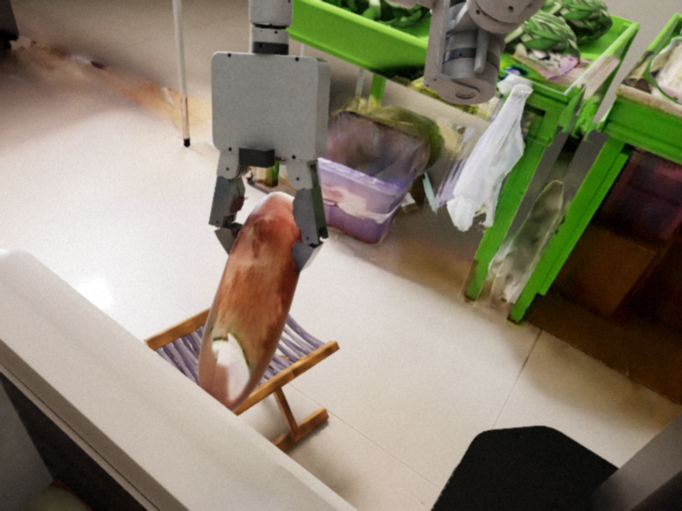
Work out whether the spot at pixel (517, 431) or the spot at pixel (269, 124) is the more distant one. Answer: spot at pixel (517, 431)
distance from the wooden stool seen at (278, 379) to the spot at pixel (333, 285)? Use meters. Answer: 0.644
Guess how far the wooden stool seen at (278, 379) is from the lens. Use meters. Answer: 1.031
